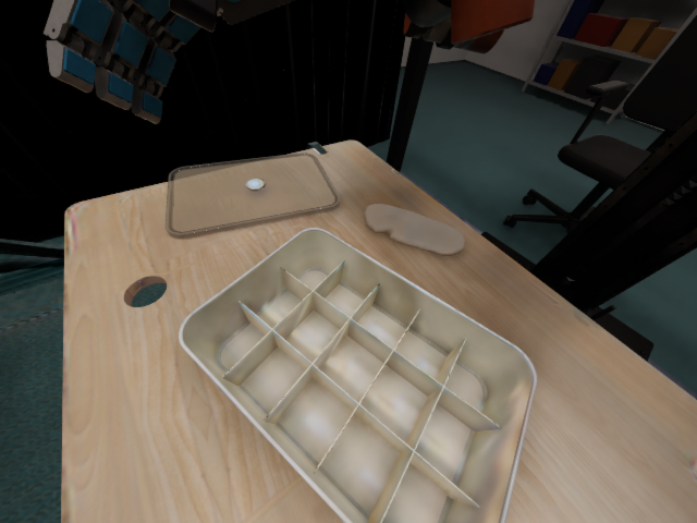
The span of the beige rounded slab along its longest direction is 183 mm.
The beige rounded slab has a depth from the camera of 449 mm.
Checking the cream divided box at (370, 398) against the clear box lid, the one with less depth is the cream divided box.
